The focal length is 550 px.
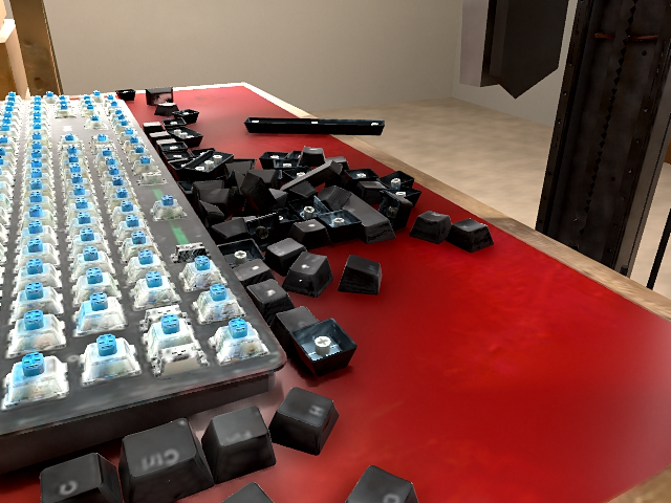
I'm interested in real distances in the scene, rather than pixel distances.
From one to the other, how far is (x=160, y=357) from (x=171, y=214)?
11.8 cm

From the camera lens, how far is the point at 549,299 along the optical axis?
0.761ft

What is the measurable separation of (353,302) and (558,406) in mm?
88

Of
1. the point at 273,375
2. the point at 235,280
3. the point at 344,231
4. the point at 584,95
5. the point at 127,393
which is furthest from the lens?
the point at 584,95

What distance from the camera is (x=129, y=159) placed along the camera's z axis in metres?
0.346

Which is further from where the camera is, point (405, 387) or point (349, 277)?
point (349, 277)

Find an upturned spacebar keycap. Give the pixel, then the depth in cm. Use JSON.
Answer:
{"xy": [353, 127], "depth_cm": 45.7}

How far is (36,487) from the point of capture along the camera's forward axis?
146mm

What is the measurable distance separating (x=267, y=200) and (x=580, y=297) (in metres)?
0.157

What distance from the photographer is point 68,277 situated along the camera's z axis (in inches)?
8.33

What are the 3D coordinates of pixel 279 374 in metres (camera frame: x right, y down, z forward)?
(-0.019, 0.042, 0.188)

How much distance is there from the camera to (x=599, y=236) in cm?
82.6

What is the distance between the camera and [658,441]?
162 millimetres

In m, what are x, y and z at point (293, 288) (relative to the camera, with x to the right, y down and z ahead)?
(-0.018, 0.016, 0.235)

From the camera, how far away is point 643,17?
696 millimetres

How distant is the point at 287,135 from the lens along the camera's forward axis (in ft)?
1.515

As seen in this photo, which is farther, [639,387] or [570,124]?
[570,124]

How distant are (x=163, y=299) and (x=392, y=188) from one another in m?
0.168
